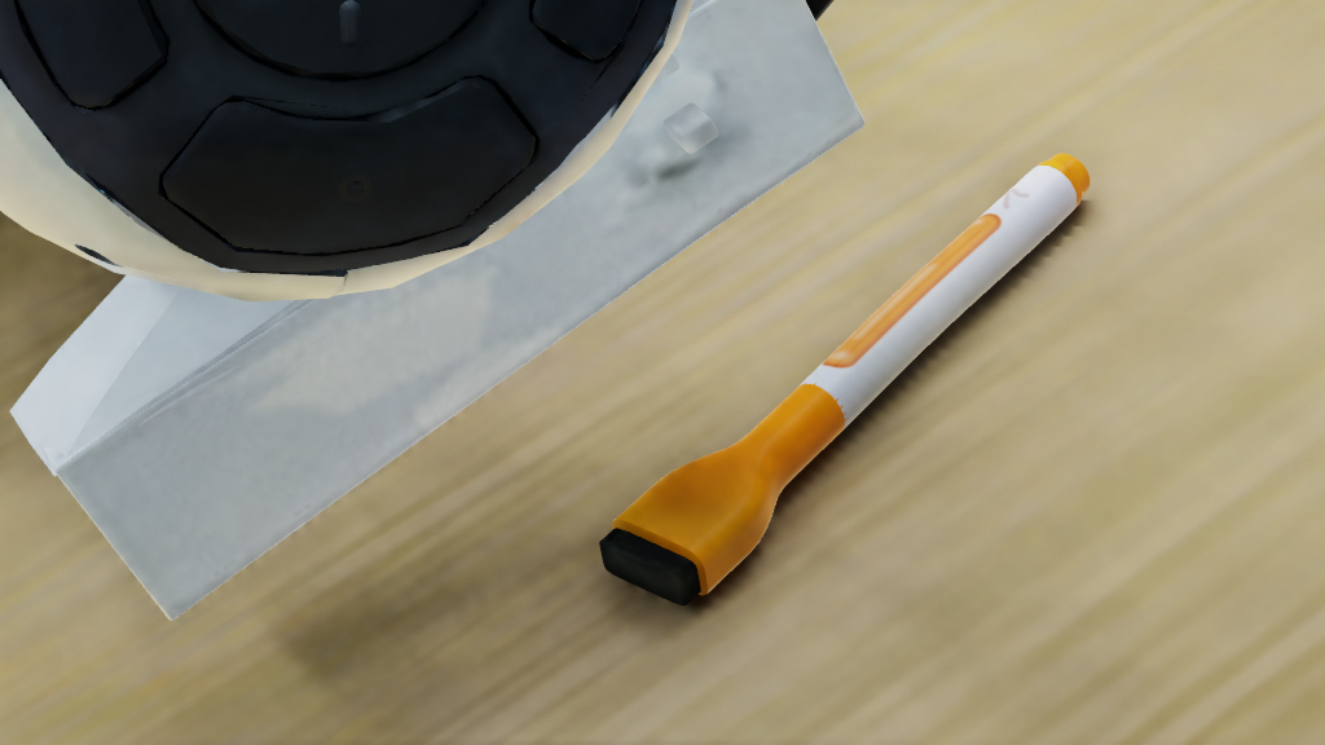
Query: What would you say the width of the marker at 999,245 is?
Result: 0.4 inches.
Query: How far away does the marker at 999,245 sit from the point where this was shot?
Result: 21.6 inches.
